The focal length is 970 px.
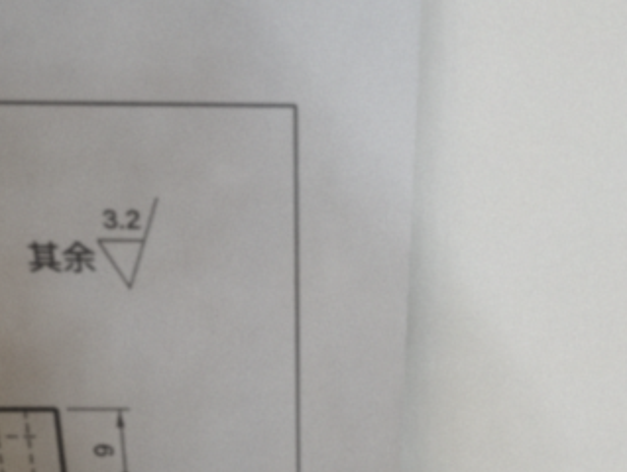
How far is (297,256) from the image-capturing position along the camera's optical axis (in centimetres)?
8.6

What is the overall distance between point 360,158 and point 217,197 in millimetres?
13

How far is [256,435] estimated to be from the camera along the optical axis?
9.2cm

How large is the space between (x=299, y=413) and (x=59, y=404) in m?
0.023

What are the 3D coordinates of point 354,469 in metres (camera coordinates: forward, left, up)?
(0.094, -0.004, -0.023)

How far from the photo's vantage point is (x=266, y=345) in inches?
3.51

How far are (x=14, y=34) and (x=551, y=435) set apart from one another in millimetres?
62

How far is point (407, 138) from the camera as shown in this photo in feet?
0.270

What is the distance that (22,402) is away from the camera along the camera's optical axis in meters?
0.091

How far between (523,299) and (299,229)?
23 millimetres

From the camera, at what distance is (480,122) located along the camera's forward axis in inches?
3.39

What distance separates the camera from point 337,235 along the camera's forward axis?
0.085 m

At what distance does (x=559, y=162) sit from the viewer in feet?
0.285

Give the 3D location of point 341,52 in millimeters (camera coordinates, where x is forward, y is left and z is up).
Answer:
(80, -2, 15)

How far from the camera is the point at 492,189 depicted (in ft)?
0.288

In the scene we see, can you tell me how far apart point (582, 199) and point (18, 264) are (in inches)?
2.00

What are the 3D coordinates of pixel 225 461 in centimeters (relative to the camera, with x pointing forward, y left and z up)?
(9.3, 0.9, -2.2)
